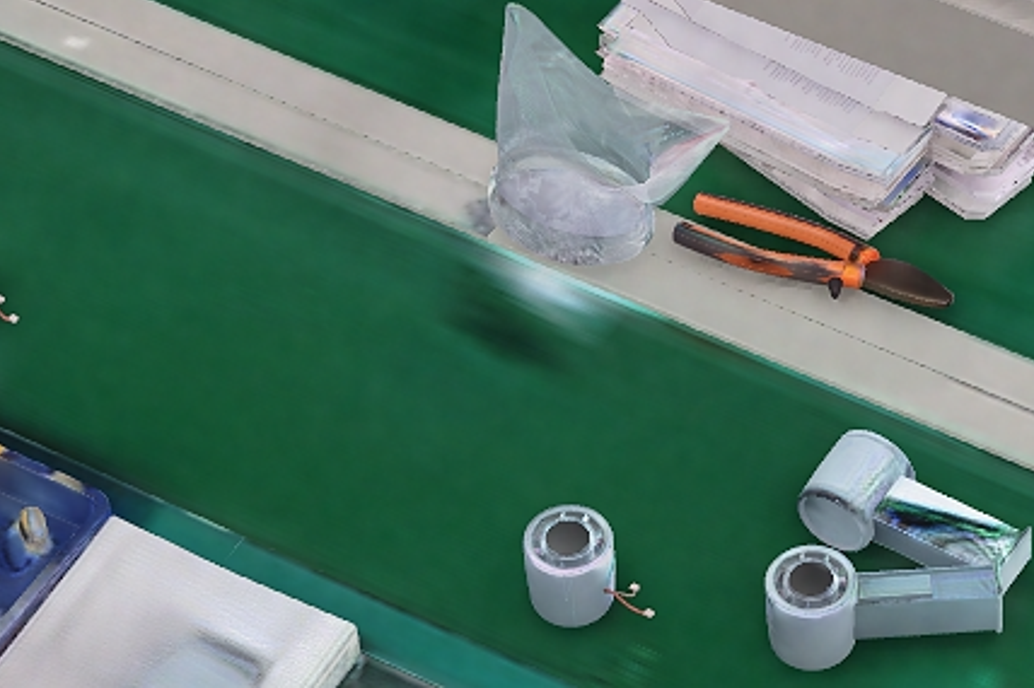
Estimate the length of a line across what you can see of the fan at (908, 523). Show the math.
True size ≈ 14.9 cm
Edges: (818, 468), (1009, 585)
Size in pixels = sqrt((1009 - 818)^2 + (585 - 468)^2) = 224 px
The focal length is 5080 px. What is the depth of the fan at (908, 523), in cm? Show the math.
Depth = focal length * true size / size in pixels = 5080 * 14.9 / 224 = 337.9 cm
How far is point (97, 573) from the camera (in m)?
3.299
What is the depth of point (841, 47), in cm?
217.3
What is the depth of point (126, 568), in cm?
330.2
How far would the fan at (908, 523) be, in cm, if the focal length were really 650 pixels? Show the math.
Depth = focal length * true size / size in pixels = 650 * 14.9 / 224 = 43.2 cm
